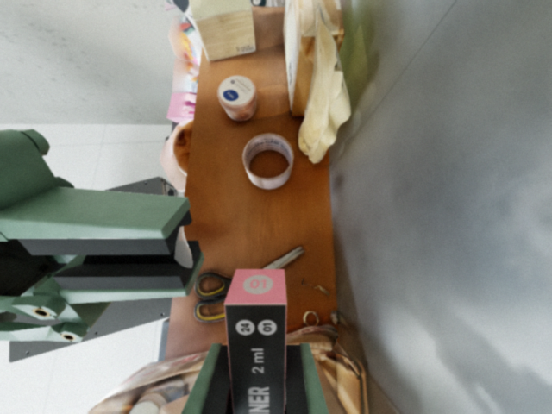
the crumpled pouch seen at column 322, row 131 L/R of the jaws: Right
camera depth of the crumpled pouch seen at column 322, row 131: 26 cm
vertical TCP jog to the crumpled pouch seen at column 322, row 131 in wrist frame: 13 cm up
